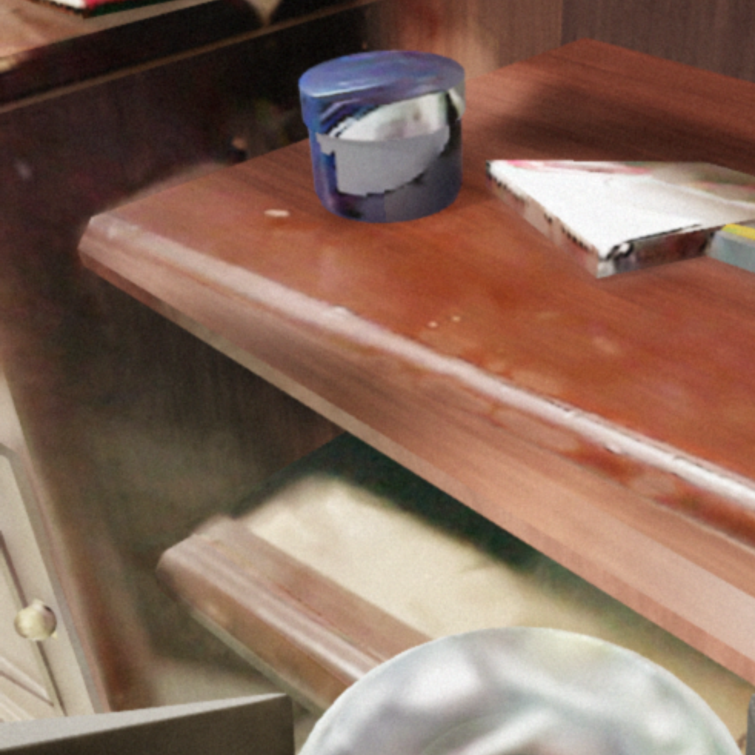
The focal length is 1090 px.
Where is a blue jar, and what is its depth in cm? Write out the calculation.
Location: (403, 149)
Edge pixels: (309, 136), (462, 136)
Apparent size = 462 − 309 = 153 px
True size ≈ 7.1 cm
Distance from the camera = focal length × true size ÷ apparent size = 1090 × 7.1 ÷ 153 = 50.6 cm
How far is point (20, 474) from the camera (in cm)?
57.5
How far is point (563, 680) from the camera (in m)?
0.12
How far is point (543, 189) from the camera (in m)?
0.50
